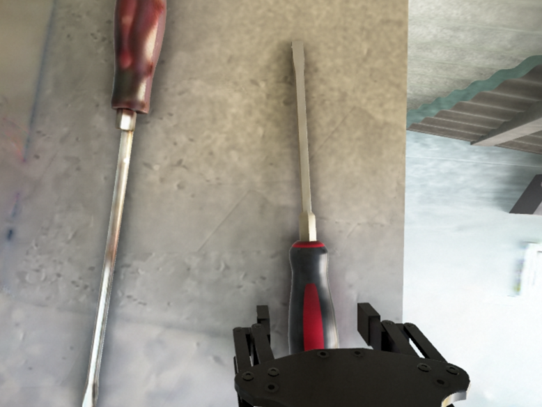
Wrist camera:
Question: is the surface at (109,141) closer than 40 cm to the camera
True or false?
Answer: True

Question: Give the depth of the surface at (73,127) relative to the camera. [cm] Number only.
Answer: 20.3

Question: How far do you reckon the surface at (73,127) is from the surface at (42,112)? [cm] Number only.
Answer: 2.4

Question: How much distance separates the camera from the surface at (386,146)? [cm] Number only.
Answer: 22.1

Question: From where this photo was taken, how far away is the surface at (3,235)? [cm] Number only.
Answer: 20.0

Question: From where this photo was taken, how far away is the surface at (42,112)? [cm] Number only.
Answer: 20.1

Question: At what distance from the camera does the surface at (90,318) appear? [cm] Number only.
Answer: 20.5

